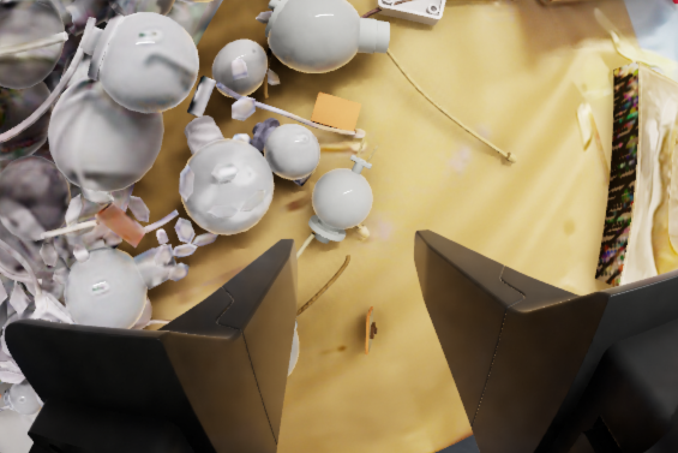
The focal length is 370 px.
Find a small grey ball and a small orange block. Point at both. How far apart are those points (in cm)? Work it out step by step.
Small grey ball: pixel (341, 204), depth ≈ 13.7 cm
Small orange block: pixel (331, 112), depth ≈ 15.6 cm
Gap across the image ≈ 3.9 cm
Depth gap = 15.6 - 13.7 = 1.9 cm
Distance = √(gap across the image² + depth gap²) = √(3.9² + 1.9²) = 4.3 cm
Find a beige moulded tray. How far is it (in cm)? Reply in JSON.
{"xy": [665, 230], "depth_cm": 14.3}
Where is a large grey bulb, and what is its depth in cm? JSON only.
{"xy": [311, 40], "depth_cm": 12.6}
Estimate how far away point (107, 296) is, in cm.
11.2
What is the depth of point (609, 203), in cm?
16.7
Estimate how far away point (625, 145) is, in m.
0.15
